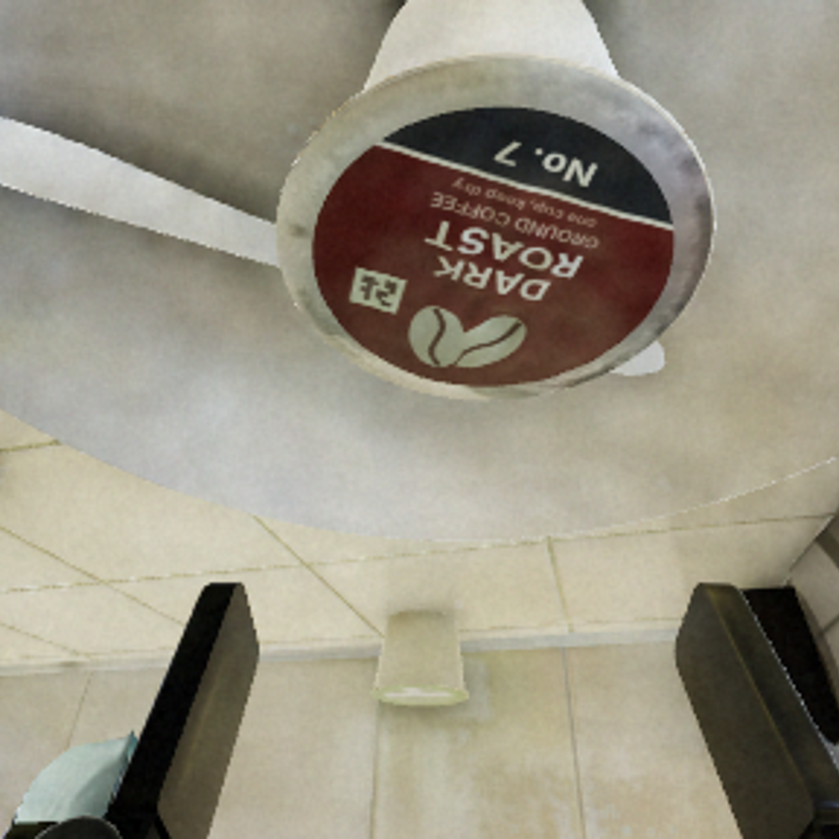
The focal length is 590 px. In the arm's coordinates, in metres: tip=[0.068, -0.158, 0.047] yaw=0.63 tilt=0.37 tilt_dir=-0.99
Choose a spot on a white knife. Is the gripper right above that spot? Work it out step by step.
White knife: pixel (97, 182)
Where the gripper would land: (461, 368)
Error right in the image ≈ -0.059 m
Error up in the image ≈ 0.060 m
Image right, in the arm's axes = (cos(yaw), sin(yaw)) = (cos(0.63), sin(0.63)) = (0.808, 0.589)
Image up, in the arm's axes = (-sin(yaw), cos(yaw)) = (-0.589, 0.808)
Move = error right · image right + error up · image up = -0.059 · (0.808, 0.589) + 0.060 · (-0.589, 0.808) = (-0.083, 0.014) m
Target = tip + move = (0.068, -0.158) + (-0.083, 0.014) = (-0.015, -0.144) m
Length of the move = √((-0.083)² + 0.014²) = 0.084 m
Lined up (within 0.02 m)? 0.084 ≥ 0.02, so no
